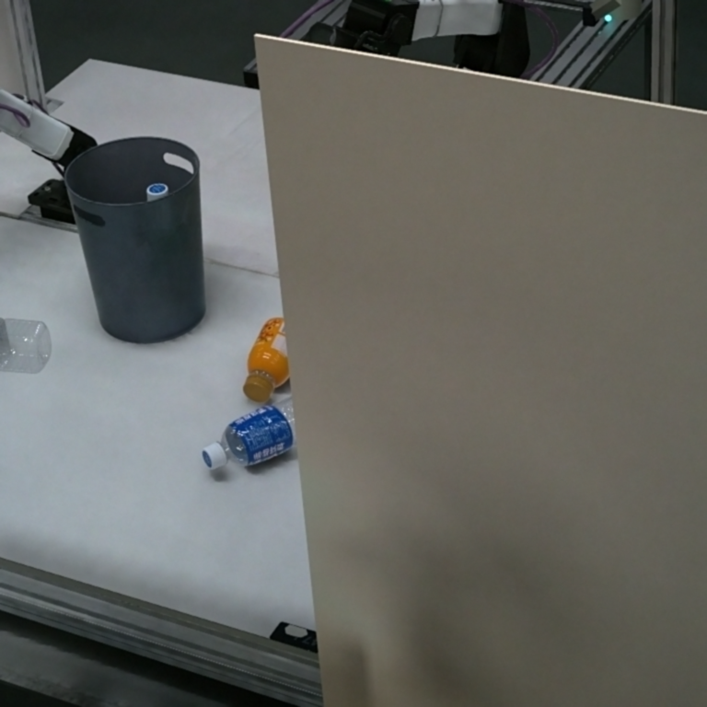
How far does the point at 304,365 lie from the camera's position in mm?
2048

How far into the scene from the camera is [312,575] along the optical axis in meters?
2.21

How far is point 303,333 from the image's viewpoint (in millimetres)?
2025

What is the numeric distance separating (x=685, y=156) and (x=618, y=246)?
11.5 centimetres

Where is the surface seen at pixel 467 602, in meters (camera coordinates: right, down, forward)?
(0.114, 0.250, 2.125)

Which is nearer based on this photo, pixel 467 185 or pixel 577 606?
pixel 467 185

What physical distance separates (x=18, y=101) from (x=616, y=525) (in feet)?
4.89

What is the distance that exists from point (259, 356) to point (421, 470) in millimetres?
900

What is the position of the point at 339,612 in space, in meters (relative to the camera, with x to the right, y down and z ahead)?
(-0.015, 0.273, 2.224)

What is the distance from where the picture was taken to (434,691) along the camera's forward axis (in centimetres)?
222.4

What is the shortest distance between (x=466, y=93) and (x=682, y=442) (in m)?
0.37

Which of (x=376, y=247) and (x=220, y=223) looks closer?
(x=376, y=247)

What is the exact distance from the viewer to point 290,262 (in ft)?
6.50

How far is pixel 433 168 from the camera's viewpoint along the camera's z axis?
6.047 feet

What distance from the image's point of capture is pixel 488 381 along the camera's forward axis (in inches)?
76.75

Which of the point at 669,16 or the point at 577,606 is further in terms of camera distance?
the point at 669,16

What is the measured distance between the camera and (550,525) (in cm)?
201.4
